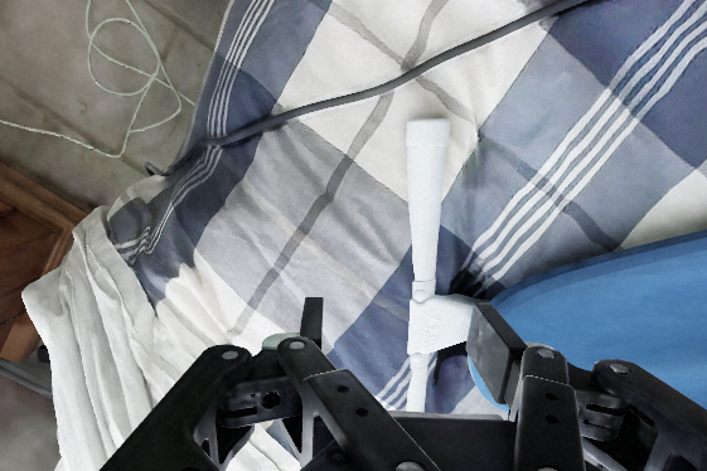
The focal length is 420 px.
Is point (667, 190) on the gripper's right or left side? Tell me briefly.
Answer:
Hmm, right.
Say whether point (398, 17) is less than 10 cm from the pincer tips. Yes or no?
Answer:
no
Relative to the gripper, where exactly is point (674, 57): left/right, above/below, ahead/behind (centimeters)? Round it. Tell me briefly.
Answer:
21 cm right, 11 cm up and 18 cm forward, gripper frame.
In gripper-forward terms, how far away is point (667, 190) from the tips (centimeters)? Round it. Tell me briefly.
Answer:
18 cm more.
